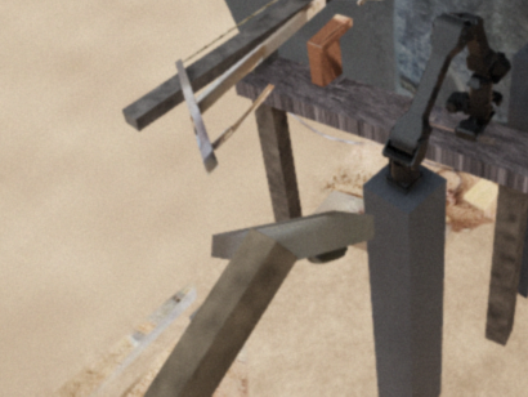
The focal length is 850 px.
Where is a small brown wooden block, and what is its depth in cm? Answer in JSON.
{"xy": [320, 66], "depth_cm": 243.7}
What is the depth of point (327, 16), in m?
3.294
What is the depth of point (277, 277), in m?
1.664
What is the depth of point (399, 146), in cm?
191.2
